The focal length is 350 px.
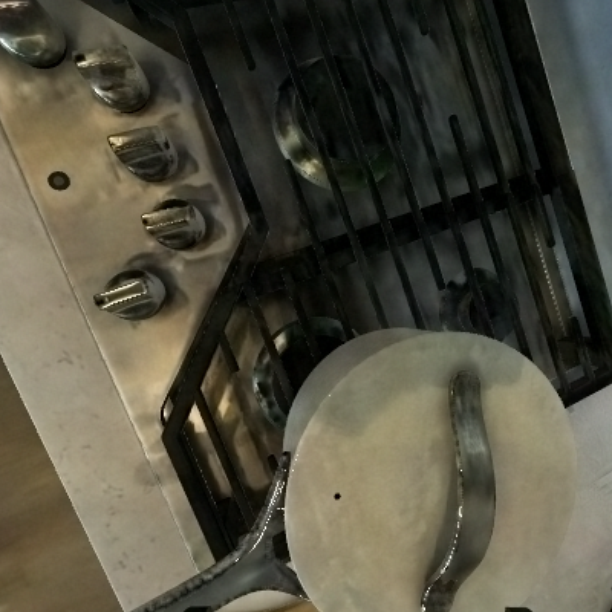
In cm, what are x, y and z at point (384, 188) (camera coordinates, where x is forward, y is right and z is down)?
(38.5, 9.6, -13.1)

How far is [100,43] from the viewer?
1.109ft

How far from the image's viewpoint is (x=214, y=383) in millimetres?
369

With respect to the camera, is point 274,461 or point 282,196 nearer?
point 274,461

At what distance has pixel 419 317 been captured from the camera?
0.327 meters

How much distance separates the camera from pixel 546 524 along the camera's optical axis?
0.214m

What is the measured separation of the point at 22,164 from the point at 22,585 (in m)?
1.484

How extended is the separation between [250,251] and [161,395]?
0.158 m

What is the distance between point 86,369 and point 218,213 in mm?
184

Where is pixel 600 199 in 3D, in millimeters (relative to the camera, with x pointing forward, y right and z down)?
(372, 360, -127)

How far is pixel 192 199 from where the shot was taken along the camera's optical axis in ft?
1.135

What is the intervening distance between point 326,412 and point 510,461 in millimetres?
129

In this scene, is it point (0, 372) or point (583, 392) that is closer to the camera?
point (583, 392)

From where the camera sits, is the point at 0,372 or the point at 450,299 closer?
the point at 450,299

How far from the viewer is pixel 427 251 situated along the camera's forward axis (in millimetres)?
328

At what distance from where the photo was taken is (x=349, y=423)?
0.200 meters

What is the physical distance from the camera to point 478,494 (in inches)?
6.97
